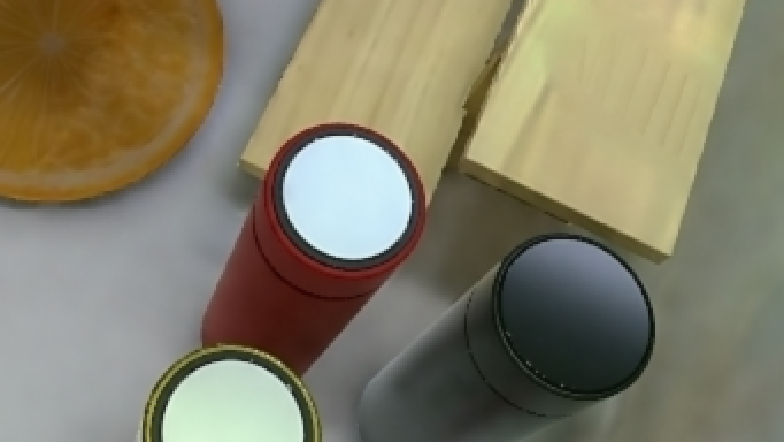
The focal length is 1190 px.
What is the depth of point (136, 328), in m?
0.65
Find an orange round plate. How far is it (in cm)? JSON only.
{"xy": [77, 40], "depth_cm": 72.1}
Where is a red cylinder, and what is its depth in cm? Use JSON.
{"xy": [313, 235], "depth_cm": 45.1}
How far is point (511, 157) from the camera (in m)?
0.53
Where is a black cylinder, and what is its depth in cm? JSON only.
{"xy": [532, 332], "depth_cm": 44.1}
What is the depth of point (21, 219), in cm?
67.0
